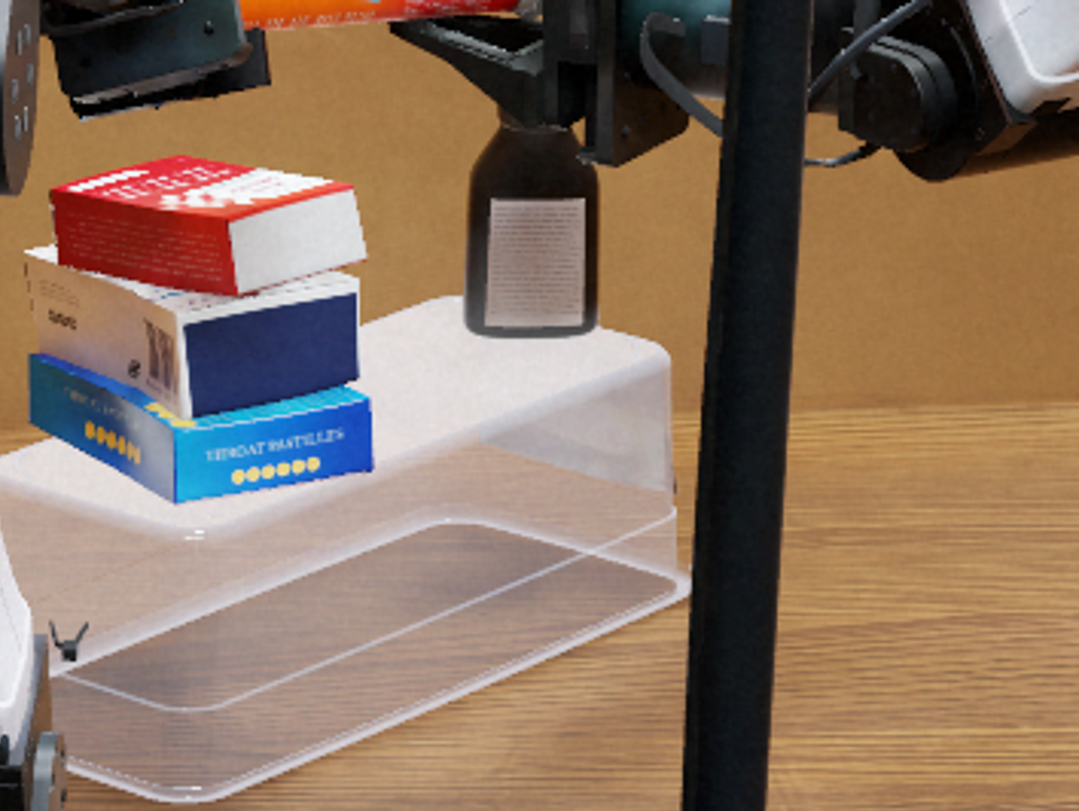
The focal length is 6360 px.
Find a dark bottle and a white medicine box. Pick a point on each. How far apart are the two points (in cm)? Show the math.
Dark bottle: at (507, 233), depth ≈ 243.4 cm
White medicine box: at (205, 330), depth ≈ 225.5 cm
Offset in the image plane ≈ 12.6 cm
Depth offset = 243.4 - 225.5 = 17.9 cm
Total distance = √(offset in the image plane² + depth offset²) = √(12.6² + 17.9²) = 21.9 cm
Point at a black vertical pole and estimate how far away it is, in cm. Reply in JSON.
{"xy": [702, 483], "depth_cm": 185.9}
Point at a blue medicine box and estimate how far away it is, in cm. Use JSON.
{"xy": [89, 403], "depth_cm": 231.4}
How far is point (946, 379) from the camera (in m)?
2.695
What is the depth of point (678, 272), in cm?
266.7
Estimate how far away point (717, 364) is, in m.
1.846
